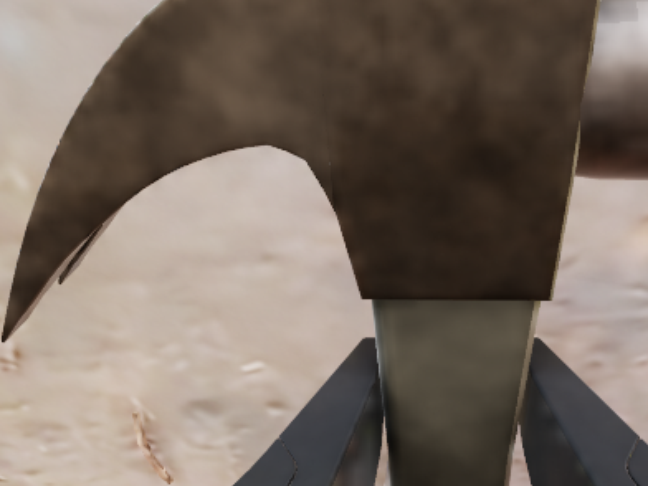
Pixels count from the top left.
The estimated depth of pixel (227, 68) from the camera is 0.074 metres.
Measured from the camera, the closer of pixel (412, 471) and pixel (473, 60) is pixel (473, 60).
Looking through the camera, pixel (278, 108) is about 0.075 metres away.
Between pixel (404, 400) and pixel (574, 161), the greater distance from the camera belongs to pixel (404, 400).
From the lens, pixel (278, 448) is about 0.083 metres away.
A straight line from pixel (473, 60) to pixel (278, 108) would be 0.024 metres long.
